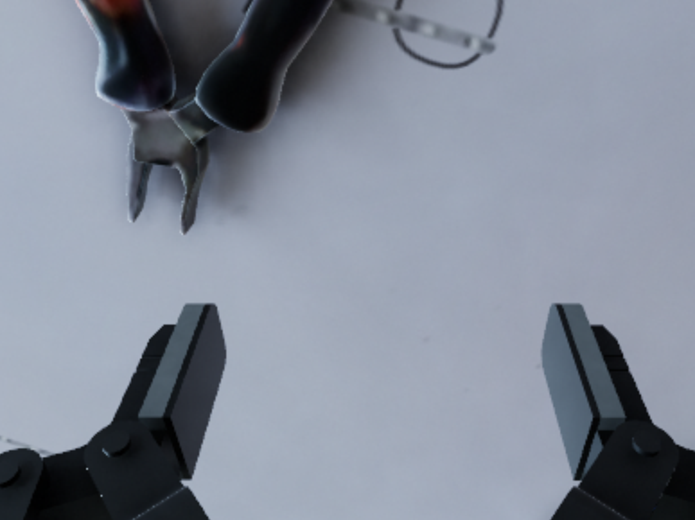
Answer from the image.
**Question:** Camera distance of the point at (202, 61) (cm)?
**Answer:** 23.7 centimeters.

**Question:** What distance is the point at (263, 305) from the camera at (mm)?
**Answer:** 317 millimeters.

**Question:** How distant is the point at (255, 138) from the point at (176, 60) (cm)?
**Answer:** 4.3 centimeters.

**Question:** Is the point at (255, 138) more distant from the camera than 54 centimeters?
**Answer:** No.

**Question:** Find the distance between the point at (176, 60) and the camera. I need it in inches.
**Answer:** 9.3 inches.

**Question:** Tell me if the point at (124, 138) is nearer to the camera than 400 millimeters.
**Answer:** Yes.

